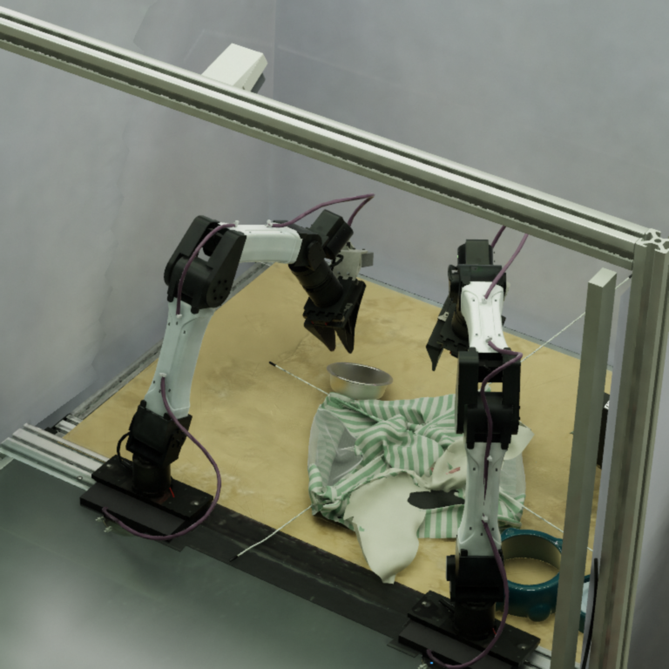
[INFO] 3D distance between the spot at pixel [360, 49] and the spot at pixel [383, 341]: 0.53 m
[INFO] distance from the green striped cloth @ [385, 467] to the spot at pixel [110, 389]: 0.56 m
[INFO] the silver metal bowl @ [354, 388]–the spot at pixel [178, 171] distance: 0.51 m
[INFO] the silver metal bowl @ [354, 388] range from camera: 4.12 m
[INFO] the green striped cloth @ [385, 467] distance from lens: 3.99 m
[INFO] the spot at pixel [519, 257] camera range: 4.31 m
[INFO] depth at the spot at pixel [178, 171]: 4.24 m
